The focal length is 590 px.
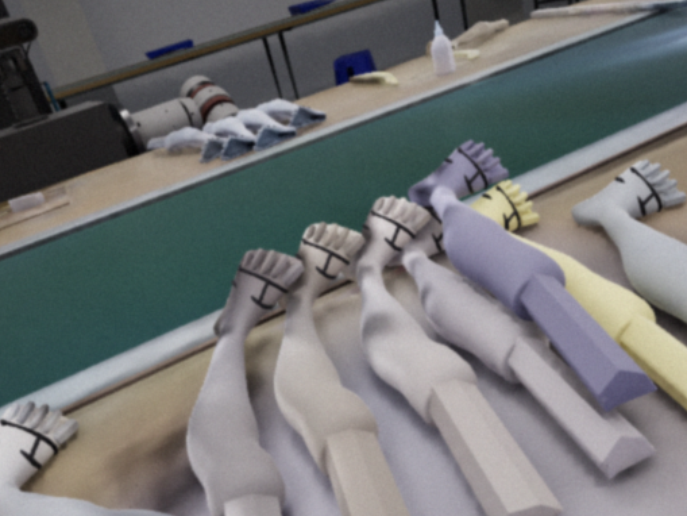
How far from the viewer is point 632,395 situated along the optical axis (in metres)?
0.214

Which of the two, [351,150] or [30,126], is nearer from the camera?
[351,150]

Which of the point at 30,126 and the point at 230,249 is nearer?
the point at 230,249

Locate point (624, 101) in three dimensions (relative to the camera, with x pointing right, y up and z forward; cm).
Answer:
(30.0, 16.7, 63.3)

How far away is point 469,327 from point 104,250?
0.471 m

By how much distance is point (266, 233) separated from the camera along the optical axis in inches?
21.73

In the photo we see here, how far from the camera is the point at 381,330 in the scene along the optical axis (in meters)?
0.286

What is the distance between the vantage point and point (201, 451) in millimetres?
244

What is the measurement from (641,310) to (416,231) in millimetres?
155

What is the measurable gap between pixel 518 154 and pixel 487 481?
420 millimetres

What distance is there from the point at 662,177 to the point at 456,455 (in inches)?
10.09

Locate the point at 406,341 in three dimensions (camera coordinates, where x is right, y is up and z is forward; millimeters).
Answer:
(29, -38, 274)

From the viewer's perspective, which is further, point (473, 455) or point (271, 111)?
point (271, 111)

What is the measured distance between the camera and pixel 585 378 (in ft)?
0.717

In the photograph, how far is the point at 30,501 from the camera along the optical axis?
22.8cm

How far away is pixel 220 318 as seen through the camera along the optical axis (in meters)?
0.356

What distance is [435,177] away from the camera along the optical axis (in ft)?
1.303

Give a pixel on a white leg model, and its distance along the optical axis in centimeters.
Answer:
(178,142), 93.6 centimeters
